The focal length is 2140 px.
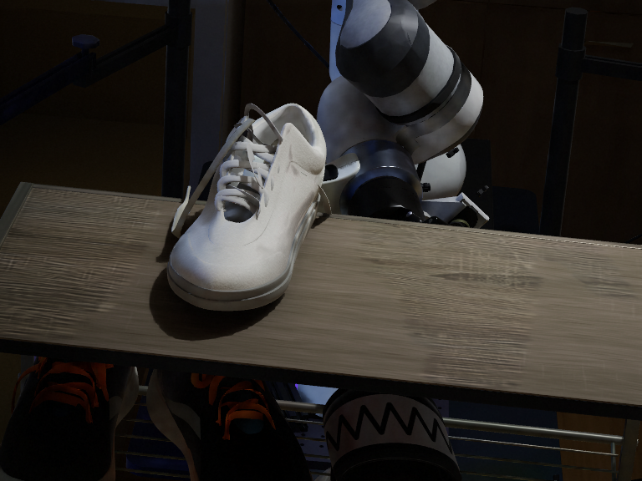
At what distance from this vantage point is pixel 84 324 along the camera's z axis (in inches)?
72.74

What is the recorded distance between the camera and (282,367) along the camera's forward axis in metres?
1.803

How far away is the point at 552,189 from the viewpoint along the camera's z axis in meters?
3.085

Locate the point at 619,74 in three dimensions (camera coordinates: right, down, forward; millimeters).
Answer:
(417, -232, 2996)

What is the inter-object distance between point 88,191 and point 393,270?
322mm

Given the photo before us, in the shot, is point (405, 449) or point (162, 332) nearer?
point (162, 332)

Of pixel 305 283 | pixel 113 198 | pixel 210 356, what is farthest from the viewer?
pixel 113 198

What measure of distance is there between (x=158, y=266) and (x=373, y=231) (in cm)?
22.2

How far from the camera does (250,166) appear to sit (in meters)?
1.943

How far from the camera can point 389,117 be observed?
2.216 metres

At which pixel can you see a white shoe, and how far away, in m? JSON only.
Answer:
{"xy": [242, 267], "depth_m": 1.850}

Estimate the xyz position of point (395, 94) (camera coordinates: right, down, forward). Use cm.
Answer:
(7.6, -14.8, 217.9)

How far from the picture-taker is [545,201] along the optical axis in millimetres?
3100

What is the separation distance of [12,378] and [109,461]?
5.369ft

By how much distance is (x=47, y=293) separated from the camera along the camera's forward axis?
1894 millimetres

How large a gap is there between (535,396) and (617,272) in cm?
25.7

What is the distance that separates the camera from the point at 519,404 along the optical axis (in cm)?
179.4

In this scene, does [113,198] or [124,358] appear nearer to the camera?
[124,358]
